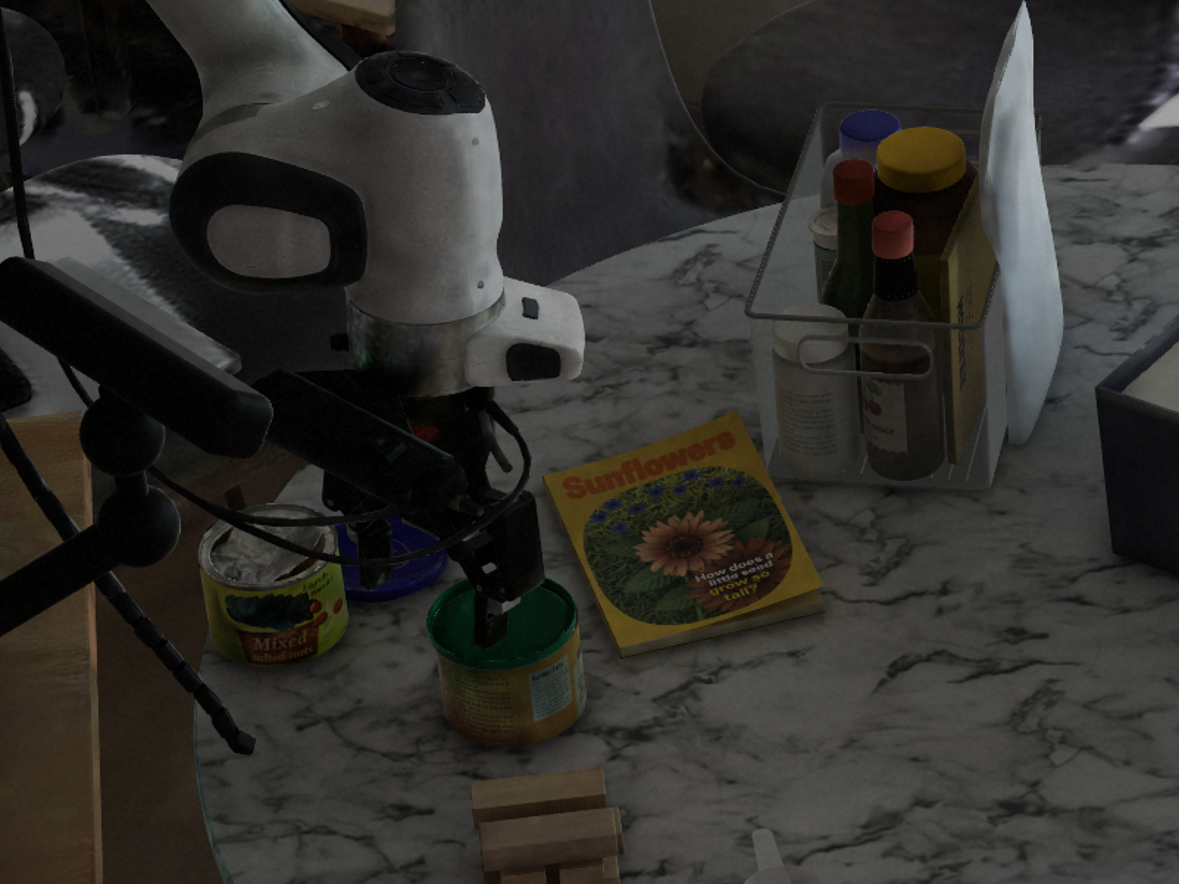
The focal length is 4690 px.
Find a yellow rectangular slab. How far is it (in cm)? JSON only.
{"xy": [662, 540], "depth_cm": 285.6}
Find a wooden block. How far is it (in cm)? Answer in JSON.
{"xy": [578, 842], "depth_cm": 257.7}
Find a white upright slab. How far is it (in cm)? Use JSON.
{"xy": [1041, 336], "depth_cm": 294.2}
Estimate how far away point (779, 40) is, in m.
3.89
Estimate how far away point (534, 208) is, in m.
3.51
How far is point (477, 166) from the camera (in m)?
2.50
